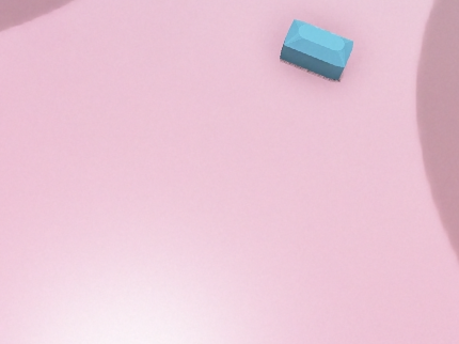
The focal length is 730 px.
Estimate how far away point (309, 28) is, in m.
0.16
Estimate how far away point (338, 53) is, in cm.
16.1
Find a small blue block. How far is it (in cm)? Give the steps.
Pixel: (326, 58)
Endpoints: (285, 37), (346, 61)
Size in the image = √((346 - 285)² + (61 - 37)²) = 66 px
Actual size ≈ 1.5 cm
Depth = focal length × actual size / size in the image = 730 × 1.5 / 66 = 16.6 cm
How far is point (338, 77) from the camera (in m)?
0.17
